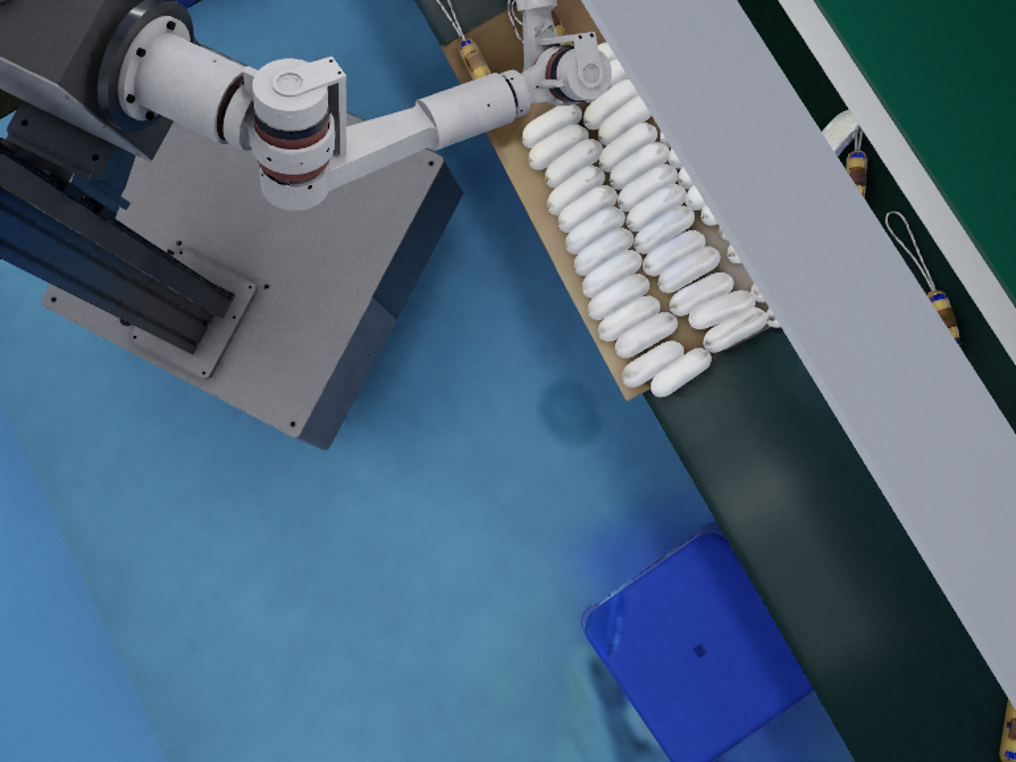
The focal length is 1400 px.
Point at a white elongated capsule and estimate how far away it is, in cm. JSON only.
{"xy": [586, 236], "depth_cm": 202.5}
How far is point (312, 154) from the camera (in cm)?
162.0
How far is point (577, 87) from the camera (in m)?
1.776
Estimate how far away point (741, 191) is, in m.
0.994
